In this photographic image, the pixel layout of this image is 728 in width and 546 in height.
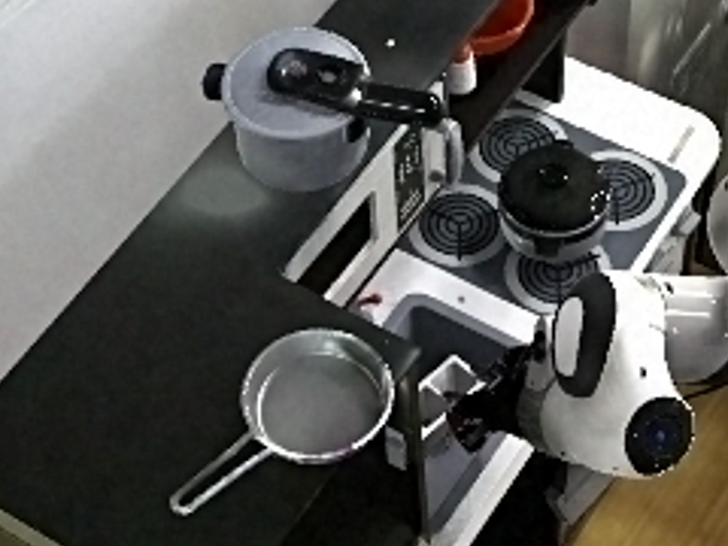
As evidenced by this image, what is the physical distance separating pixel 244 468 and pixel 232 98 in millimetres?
338

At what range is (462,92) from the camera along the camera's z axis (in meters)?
1.891

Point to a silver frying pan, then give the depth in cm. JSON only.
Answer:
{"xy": [350, 395], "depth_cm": 149.4}

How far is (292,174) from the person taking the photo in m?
1.596

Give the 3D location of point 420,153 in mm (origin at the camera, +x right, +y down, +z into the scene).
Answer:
(54, -115, 1740)

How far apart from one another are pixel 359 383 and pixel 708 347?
1.063 ft

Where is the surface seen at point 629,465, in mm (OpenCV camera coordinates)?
(226, 164, 1551)

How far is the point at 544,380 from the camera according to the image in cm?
165.7

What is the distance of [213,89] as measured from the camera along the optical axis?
5.252 ft

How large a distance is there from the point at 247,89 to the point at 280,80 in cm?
3.3

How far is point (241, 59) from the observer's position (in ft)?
5.263

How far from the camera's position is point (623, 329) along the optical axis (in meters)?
1.563

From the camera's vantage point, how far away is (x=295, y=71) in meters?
1.570

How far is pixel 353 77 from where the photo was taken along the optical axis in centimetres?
156.8
